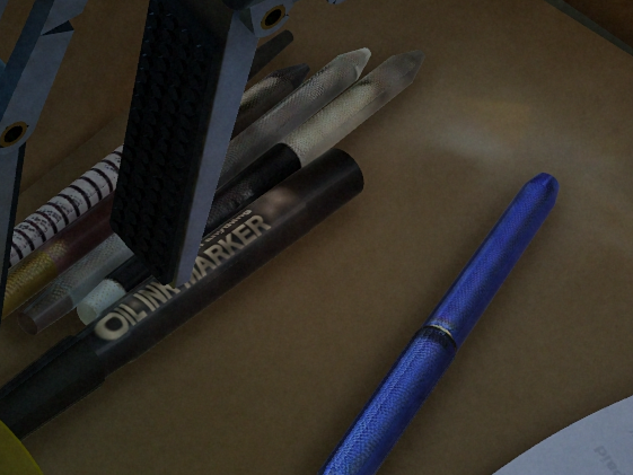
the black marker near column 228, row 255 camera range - 708 millimetres
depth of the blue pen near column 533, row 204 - 748 millimetres
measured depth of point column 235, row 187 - 729 millimetres
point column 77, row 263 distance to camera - 706 millimetres
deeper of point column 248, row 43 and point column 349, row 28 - point column 349, row 28
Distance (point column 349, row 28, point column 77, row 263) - 131 millimetres
